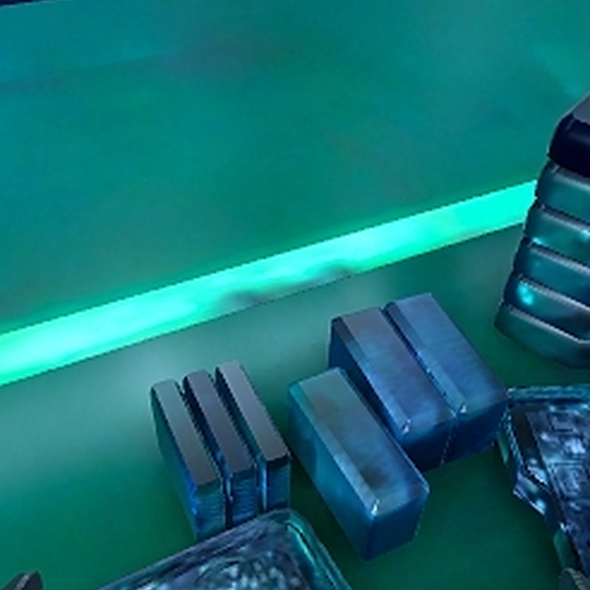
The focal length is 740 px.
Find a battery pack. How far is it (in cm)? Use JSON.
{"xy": [382, 478], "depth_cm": 32.9}
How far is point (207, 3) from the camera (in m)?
0.78
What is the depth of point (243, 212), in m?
0.54
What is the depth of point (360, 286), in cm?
49.0
